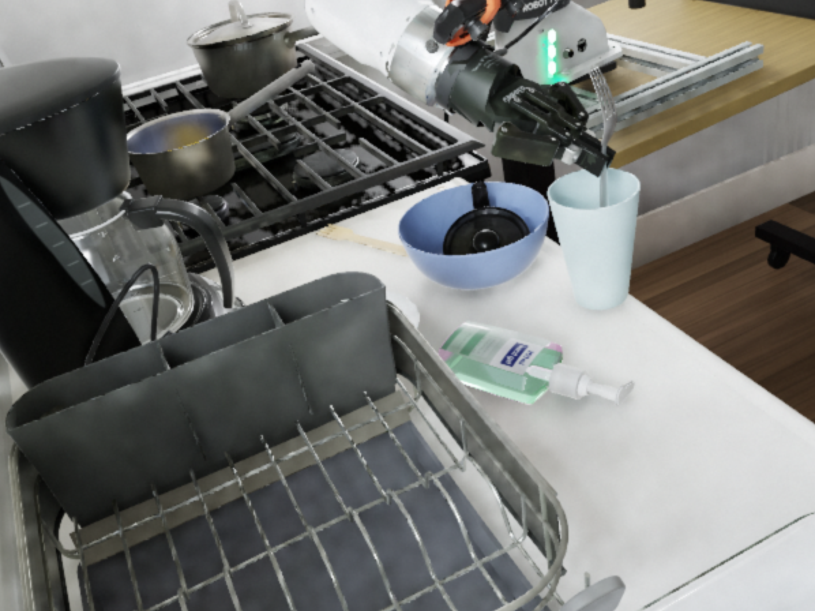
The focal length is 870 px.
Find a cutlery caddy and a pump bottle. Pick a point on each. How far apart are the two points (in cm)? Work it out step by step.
Cutlery caddy: at (149, 401), depth ≈ 66.6 cm
Pump bottle: at (494, 349), depth ≈ 80.4 cm
Difference in the image plane ≈ 27.3 cm
Depth difference = 80.4 - 66.6 = 13.8 cm
Straight-line distance = sqrt(difference in the image plane^2 + depth difference^2) = sqrt(27.3^2 + 13.8^2) = 30.6 cm
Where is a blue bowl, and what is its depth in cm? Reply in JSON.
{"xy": [435, 218], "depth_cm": 105.0}
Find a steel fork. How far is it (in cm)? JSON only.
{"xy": [608, 117], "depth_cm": 79.6}
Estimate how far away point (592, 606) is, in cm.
45.8
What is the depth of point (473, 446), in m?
0.664
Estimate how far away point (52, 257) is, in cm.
77.6
